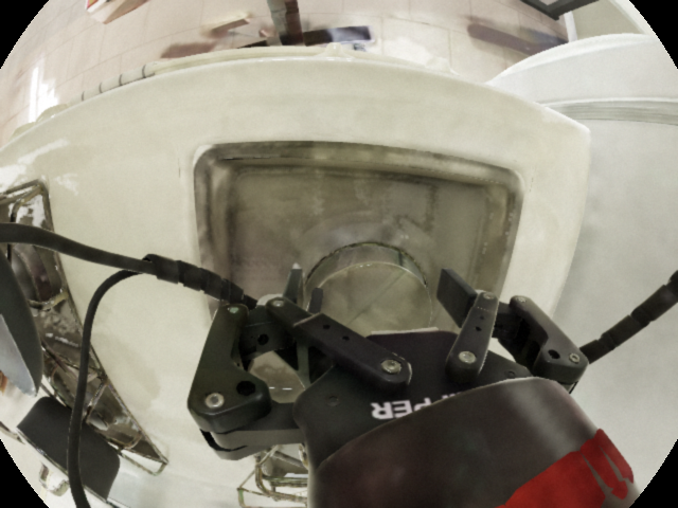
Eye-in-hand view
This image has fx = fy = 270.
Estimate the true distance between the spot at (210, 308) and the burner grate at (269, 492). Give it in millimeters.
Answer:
about 189 millimetres
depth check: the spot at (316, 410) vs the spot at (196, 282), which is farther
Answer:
the spot at (196, 282)
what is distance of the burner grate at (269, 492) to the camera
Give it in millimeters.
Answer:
about 174 millimetres
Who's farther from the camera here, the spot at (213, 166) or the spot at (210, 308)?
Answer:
the spot at (210, 308)
